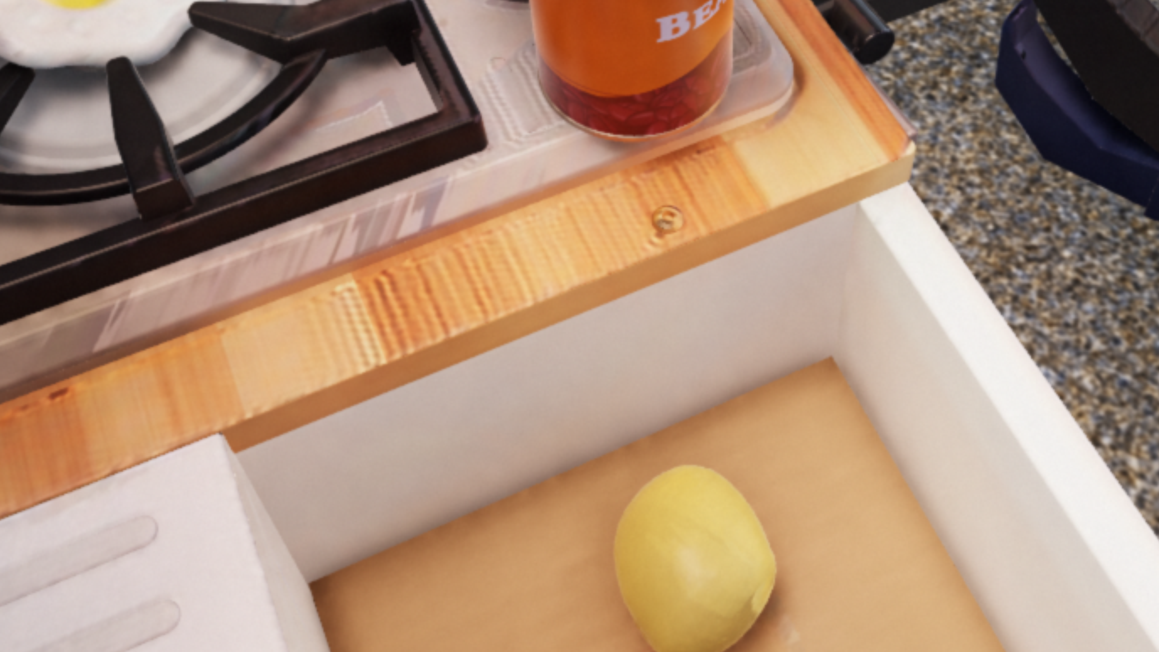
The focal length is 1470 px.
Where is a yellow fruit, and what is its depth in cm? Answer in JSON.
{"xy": [706, 533], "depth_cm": 33.2}
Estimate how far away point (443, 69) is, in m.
0.32
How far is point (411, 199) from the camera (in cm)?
31.3
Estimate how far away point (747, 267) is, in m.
0.34
